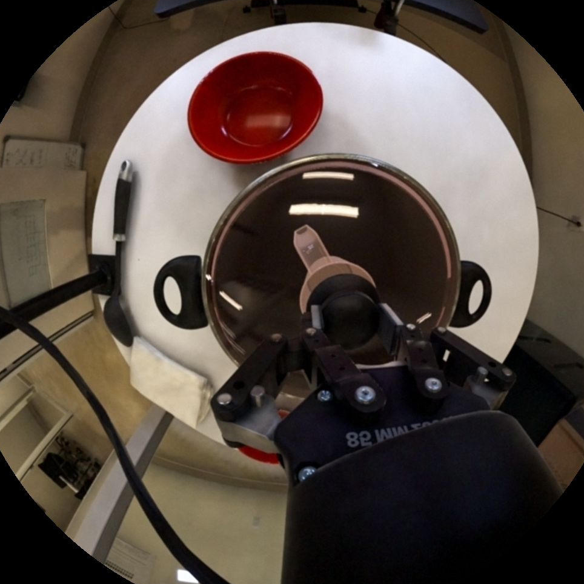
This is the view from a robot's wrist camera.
> camera distance: the black pot at [186, 279] less than the white cloth at [174, 388]? Answer in JSON.
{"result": true}
> distance camera the spot at [511, 209]
Answer in centimetres. No need to be exact. Answer in JSON.
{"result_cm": 27}
> Depth of the spot at [225, 160] from the viewer? Answer in centimetres. No need to be exact. Answer in JSON.
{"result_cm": 22}
> Compute the norm of the vector from the black cooking utensil at [117, 325] to the white cloth at [174, 388]. Answer in centimetres. No need to be exact. Answer in JSON.
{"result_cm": 16}
> How far does the camera sit from the black cooking utensil at [117, 325]? Answer in centimetres. No need to be exact. Answer in JSON.
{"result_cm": 32}
> How far from the camera would you say the spot at [369, 101] is? Answer in centimetres. No need to be exact. Answer in JSON.
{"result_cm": 24}
